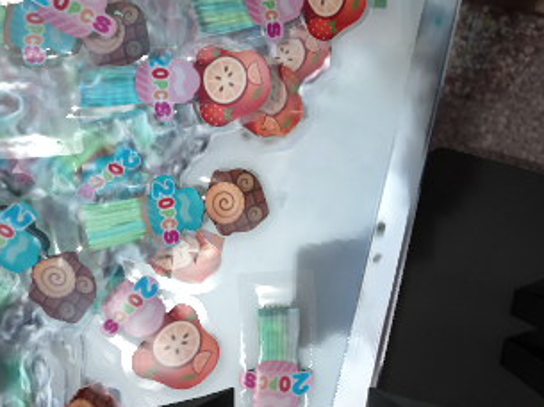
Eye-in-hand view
TCP approach offset of the candy packets @ (50,56) ... 3 centimeters
the clear candy packet @ (280,386) along-axis offset from the jaw tips ... 7 centimeters
TCP correction for the candy packets @ (50,56) ... Left by 16 centimeters and up by 20 centimeters
the surface at (213,79) from gripper fingertips ... 21 centimeters
